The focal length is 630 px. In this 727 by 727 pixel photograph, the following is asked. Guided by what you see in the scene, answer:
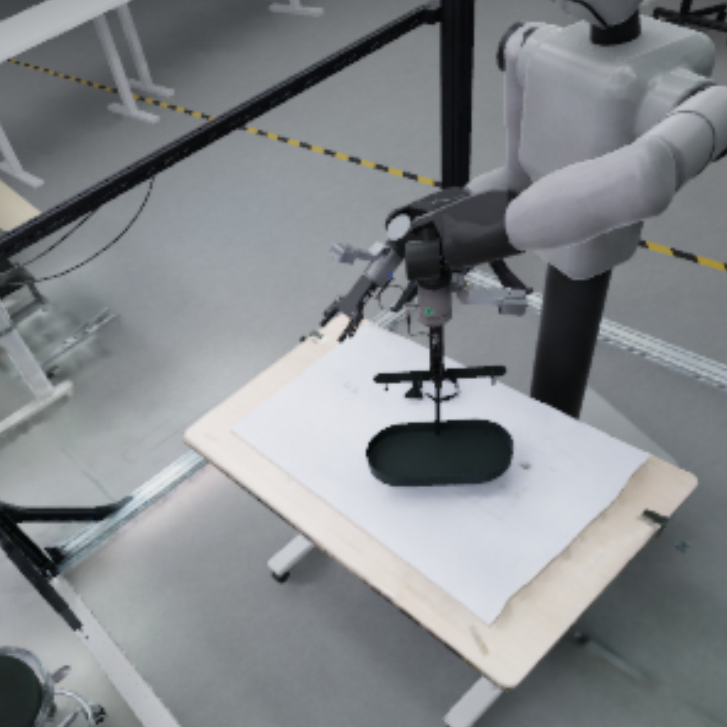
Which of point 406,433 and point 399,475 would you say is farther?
point 406,433

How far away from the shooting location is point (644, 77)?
1134 millimetres

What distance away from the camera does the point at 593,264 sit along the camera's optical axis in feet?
4.46

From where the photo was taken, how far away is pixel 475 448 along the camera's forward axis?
1354 millimetres

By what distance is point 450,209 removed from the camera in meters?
1.06

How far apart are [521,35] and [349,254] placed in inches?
18.82

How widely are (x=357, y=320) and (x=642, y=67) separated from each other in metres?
0.68

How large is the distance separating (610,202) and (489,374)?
1.480 ft

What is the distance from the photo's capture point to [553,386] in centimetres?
161.0

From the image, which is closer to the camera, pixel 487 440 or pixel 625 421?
pixel 487 440

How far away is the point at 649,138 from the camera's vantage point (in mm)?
863

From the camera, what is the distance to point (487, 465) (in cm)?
131.3

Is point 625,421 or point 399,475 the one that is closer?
point 399,475

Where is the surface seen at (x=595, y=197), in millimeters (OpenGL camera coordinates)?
(280, 186, -879)

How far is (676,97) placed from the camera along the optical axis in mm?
1100

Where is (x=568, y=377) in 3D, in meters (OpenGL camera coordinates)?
(0.483, -0.047, -1.584)

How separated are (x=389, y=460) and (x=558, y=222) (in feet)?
2.00
